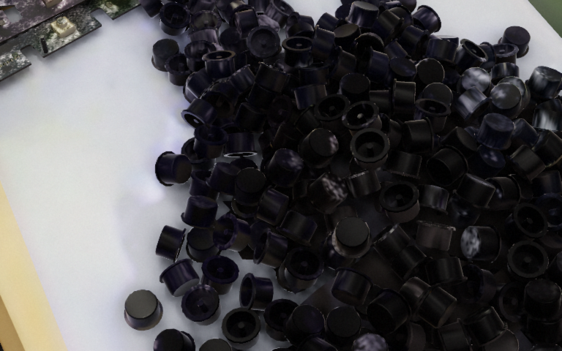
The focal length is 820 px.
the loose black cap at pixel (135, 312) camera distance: 429 mm
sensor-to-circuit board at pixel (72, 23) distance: 540 mm
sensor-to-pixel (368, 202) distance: 447 mm
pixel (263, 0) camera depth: 547 mm
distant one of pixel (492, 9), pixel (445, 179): pixel (492, 9)
